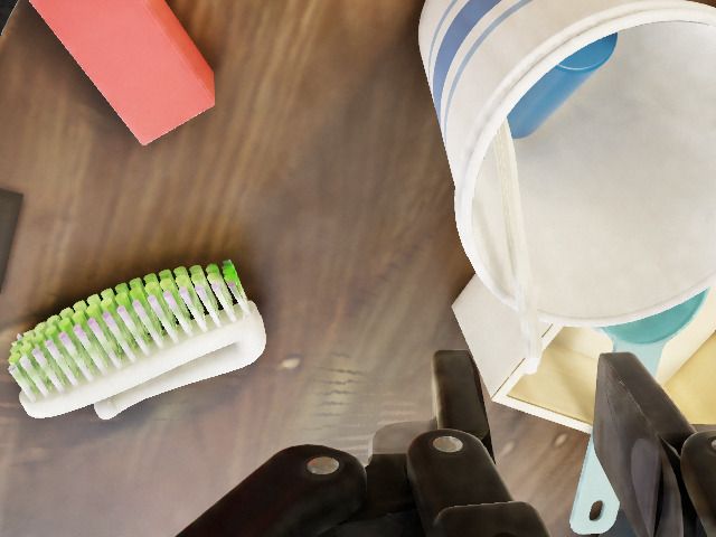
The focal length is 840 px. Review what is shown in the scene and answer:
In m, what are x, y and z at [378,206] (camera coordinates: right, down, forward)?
(0.008, -0.025, 0.338)

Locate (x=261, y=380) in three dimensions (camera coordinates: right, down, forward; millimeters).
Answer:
(-44, 51, 381)

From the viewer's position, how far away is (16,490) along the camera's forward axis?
0.395 meters

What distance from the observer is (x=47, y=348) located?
1.055ft

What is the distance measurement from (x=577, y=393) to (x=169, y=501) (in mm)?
206

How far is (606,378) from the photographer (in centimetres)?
15.8

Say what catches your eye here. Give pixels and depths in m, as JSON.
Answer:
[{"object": "red block", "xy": [176, 78], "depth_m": 0.266}, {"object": "off-white utensil", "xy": [515, 254], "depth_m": 0.216}, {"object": "scrub brush", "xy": [88, 359], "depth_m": 0.347}]

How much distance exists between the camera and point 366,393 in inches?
15.56

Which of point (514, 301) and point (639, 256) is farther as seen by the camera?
point (639, 256)

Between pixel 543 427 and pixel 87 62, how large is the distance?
0.286m

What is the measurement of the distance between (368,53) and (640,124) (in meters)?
0.098

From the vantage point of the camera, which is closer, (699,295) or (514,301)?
(514,301)

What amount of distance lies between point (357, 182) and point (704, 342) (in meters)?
0.196

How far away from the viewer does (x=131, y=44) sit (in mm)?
258

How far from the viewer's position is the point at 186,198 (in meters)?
0.322

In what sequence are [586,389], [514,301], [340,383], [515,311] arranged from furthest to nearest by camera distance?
1. [340,383]
2. [586,389]
3. [515,311]
4. [514,301]

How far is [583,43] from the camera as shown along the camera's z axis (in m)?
0.182

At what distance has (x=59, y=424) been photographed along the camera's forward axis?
37.7 cm
